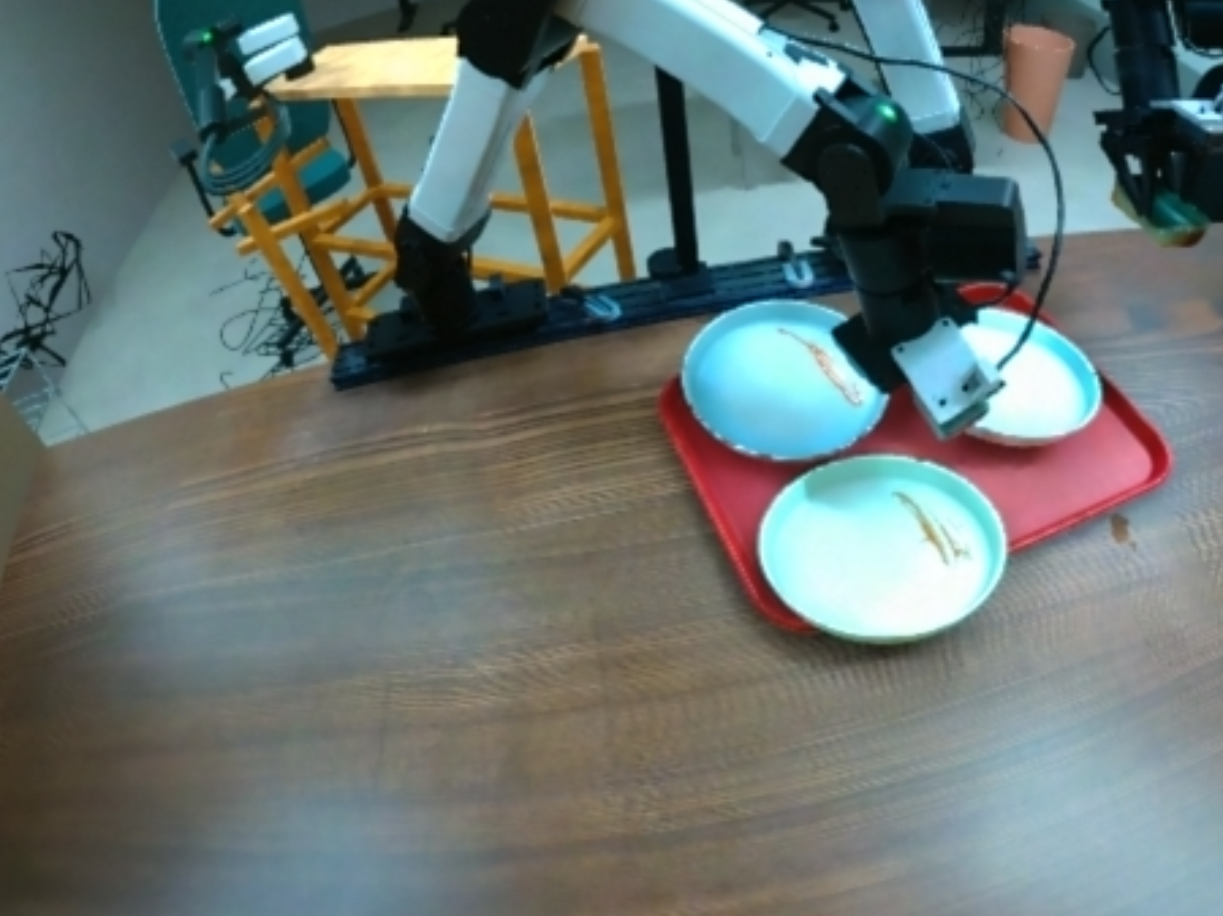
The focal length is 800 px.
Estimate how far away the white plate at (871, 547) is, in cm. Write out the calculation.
Physical size ≈ 18.4 cm
Edge pixels: (761, 550), (1005, 550)
Apparent size = 1005 - 761 = 244 px
Distance from the camera = focal length · physical size / apparent size = 800 · 18.4 / 244 = 60.3 cm
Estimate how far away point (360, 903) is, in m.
0.47
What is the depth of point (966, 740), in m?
0.51
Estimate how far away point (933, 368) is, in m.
0.55
